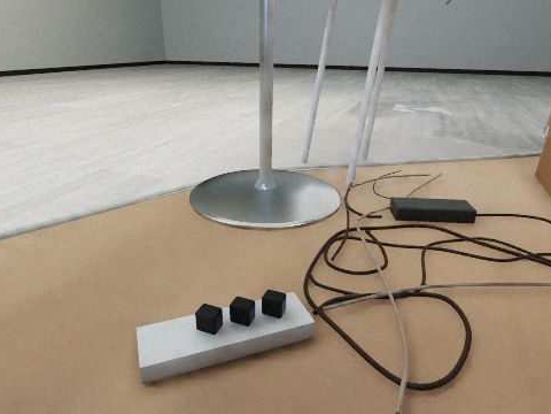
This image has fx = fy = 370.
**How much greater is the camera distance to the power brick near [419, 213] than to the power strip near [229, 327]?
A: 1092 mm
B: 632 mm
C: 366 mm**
C

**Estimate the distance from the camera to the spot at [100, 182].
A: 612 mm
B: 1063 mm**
B

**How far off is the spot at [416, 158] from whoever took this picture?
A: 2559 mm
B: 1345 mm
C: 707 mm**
B

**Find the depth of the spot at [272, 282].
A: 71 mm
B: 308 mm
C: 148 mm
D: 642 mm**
D

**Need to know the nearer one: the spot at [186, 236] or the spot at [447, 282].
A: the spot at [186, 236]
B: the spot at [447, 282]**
B

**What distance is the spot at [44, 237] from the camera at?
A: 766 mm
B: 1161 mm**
A

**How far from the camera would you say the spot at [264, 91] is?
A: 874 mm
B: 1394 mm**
A

